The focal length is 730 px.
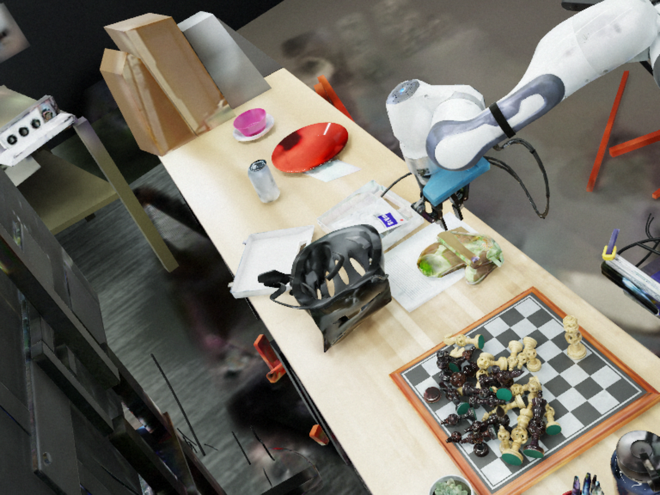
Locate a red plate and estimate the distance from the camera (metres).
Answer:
(305, 153), 2.336 metres

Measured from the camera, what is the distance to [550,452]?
130.3 centimetres

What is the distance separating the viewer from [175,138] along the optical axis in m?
2.63

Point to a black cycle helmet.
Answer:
[351, 239]

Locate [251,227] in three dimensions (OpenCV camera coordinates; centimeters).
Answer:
(-23.0, -5.9, 214.1)

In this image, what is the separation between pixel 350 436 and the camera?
58.68 inches

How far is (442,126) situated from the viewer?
50.44 inches

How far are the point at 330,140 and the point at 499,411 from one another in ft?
4.13

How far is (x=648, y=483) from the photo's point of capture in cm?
103.9

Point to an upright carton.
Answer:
(177, 80)

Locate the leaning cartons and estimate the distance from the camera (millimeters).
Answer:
[154, 107], 2538 millimeters

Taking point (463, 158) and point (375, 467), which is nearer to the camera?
point (463, 158)

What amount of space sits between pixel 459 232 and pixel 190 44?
51.67 inches

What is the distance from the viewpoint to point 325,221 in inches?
77.92

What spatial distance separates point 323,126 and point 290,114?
0.711ft

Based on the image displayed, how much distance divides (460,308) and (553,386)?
1.016 ft

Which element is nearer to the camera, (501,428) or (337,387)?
(501,428)

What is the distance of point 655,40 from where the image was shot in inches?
45.87

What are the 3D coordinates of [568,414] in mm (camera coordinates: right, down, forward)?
(439, 307, 1347)

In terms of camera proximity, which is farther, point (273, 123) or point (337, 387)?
point (273, 123)

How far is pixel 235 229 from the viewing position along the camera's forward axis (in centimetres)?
216.1
